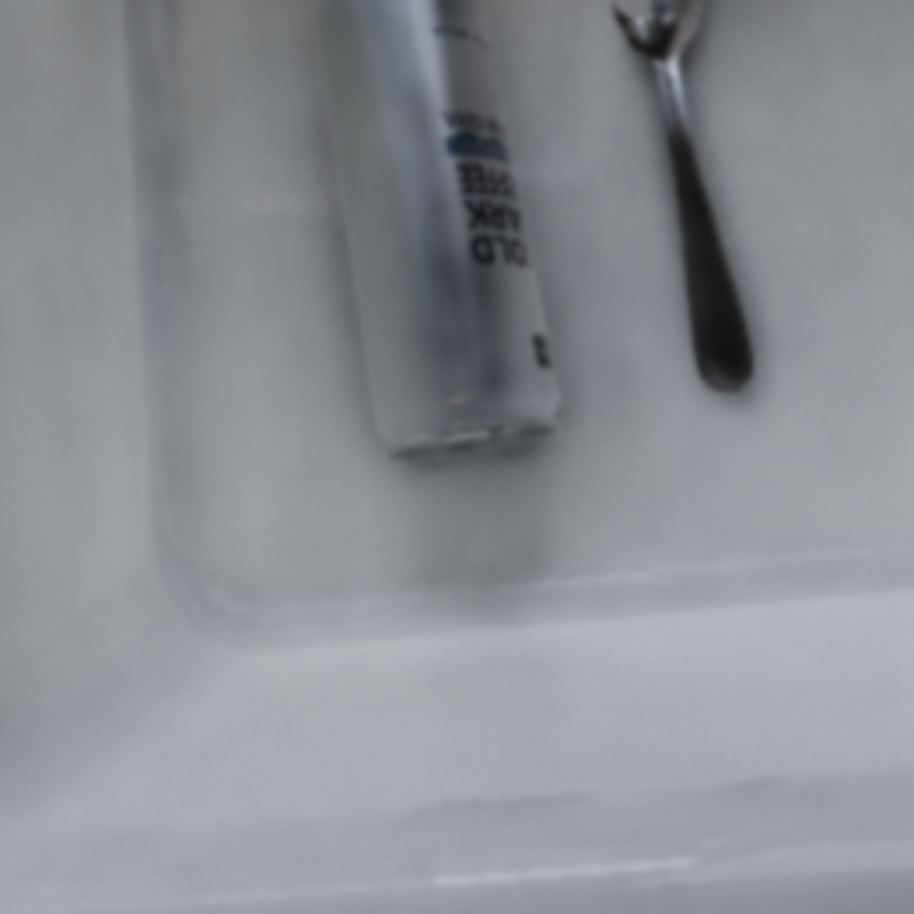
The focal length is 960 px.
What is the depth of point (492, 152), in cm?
29.4
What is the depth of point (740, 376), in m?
0.316
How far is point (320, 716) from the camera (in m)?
0.209
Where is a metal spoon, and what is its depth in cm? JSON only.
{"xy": [705, 260], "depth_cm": 32.5}
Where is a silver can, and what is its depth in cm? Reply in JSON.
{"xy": [404, 232], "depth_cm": 28.4}
